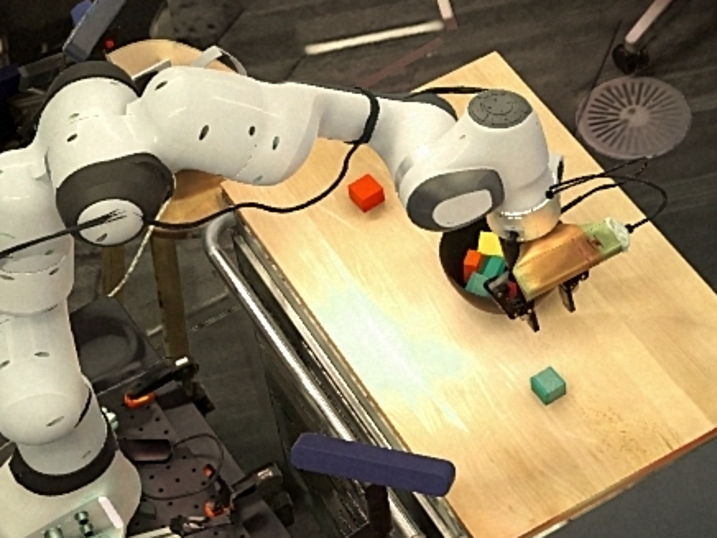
Which of these two is further from the camera: the point at <362, 135>, the point at <530, 94>?
the point at <530, 94>

Which of these two is further from the camera: the point at <275, 407>, the point at <584, 301>?
the point at <275, 407>

Which of these two is further from the camera: the point at <489, 183>, the point at <633, 273>?
the point at <633, 273>

What is the depth value of the point at <94, 494> (feet)?
8 feet

Measure the straight-line distance from the point at <530, 94> to the point at <633, 273>. Report lengths in feet.
1 foot

